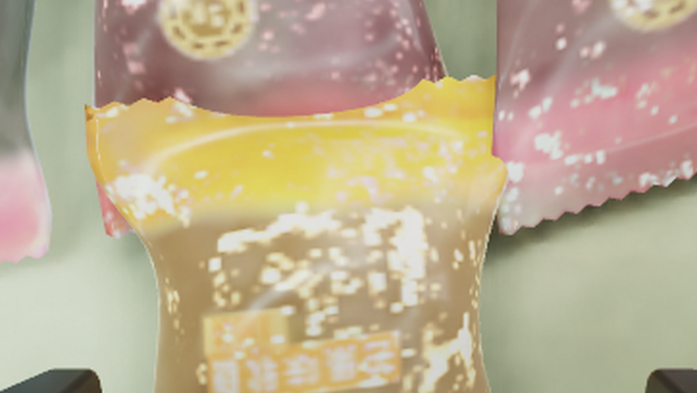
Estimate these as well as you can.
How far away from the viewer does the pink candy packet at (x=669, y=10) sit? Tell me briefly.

11.0 centimetres from the camera.

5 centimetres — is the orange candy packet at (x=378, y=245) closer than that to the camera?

nope

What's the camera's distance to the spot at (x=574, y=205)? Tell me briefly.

About 12.5 centimetres from the camera.

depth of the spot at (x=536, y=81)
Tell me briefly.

It's 11.6 centimetres away.

